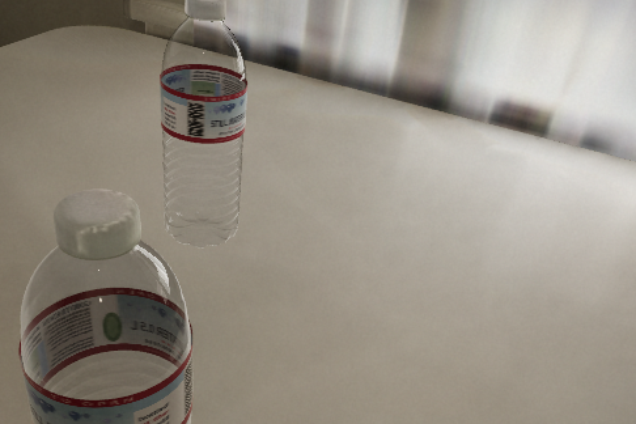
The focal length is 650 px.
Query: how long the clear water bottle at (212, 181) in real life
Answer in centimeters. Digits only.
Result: 17.7
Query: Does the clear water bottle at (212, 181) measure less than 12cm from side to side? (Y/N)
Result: Y
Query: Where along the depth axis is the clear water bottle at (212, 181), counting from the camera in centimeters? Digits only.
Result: 50.5
